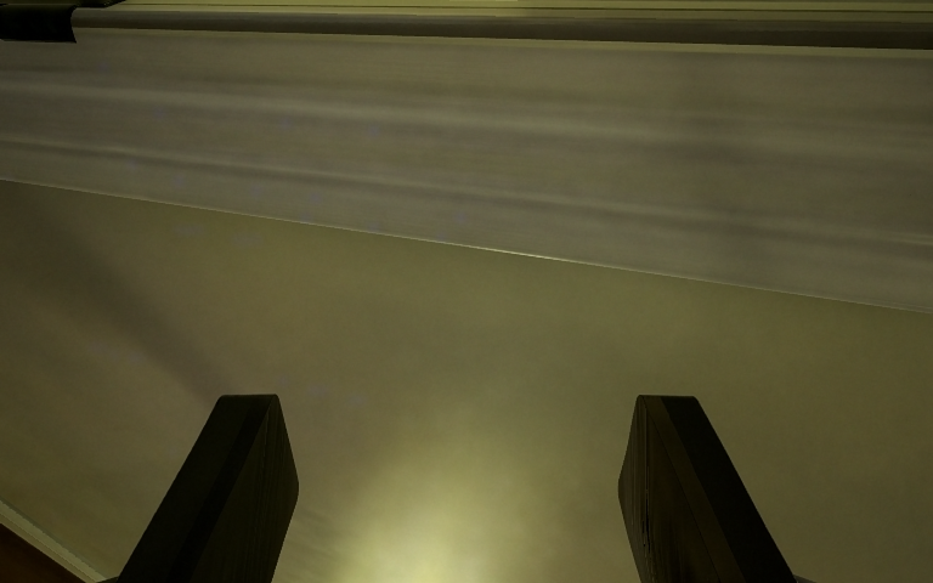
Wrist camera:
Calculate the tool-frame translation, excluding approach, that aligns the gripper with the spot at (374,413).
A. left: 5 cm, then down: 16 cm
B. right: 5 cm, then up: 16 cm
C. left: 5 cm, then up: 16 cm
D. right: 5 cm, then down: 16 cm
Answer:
A.
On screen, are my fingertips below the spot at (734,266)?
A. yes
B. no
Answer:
A.
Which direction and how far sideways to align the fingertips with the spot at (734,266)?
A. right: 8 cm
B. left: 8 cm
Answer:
A.
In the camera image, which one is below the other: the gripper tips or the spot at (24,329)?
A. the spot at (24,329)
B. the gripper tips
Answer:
B.
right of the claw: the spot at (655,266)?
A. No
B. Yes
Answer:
B.
